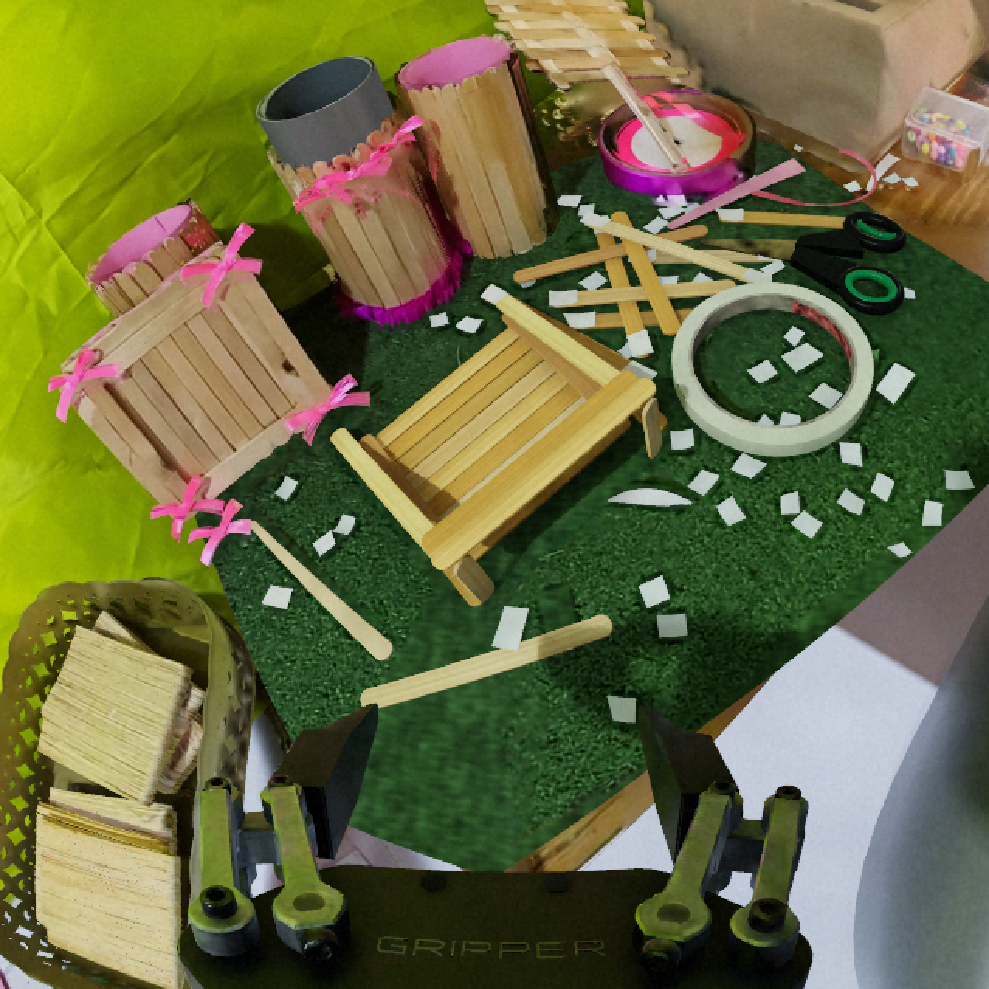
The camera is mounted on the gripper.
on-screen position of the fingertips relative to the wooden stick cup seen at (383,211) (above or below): Below.
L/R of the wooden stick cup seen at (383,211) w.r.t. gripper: Left.
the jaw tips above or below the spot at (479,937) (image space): Above.
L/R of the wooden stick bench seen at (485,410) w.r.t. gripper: Left.
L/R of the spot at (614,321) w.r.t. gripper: Right.
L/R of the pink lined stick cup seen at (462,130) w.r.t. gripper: Left.
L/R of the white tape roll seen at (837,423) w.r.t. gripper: Right.
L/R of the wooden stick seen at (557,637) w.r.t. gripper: Right.
